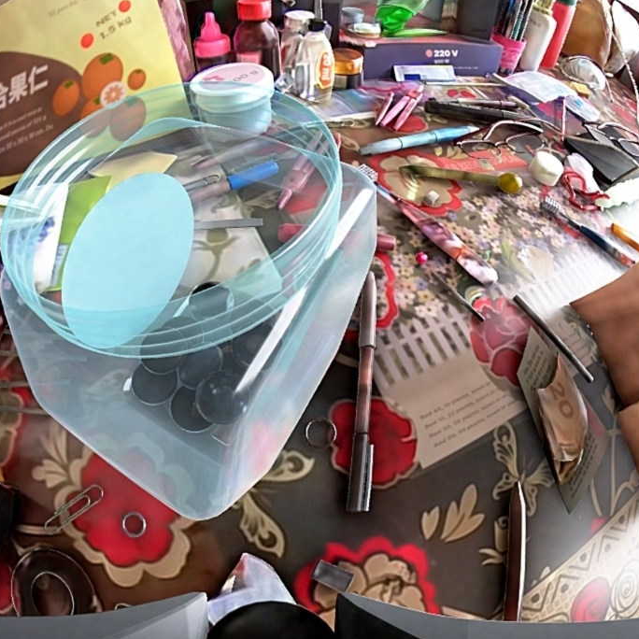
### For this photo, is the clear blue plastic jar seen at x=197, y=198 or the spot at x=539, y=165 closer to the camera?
The clear blue plastic jar seen at x=197, y=198 is in front.

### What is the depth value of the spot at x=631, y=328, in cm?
Somewhere near 19.7 centimeters.

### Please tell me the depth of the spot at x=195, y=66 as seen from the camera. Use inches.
Approximately 12.3 inches.

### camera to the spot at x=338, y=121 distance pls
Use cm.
I'd estimate 32.6 centimeters.

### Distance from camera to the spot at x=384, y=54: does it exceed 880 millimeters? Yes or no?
no

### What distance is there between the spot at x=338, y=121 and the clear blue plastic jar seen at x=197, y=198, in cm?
19.7 centimeters

